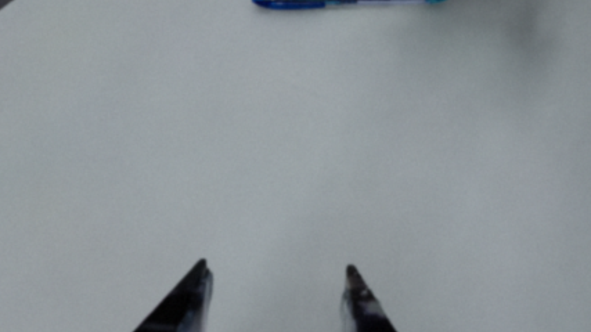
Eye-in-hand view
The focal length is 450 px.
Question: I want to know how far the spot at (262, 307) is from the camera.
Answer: The depth is 23.0 centimetres.

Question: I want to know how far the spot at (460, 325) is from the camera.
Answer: The depth is 22.5 centimetres.

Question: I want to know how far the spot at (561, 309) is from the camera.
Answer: The depth is 22.8 centimetres.

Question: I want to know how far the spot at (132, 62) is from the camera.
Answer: The depth is 30.3 centimetres.

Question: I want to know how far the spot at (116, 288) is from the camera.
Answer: The depth is 23.5 centimetres.

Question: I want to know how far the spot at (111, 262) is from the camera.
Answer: The depth is 24.1 centimetres.

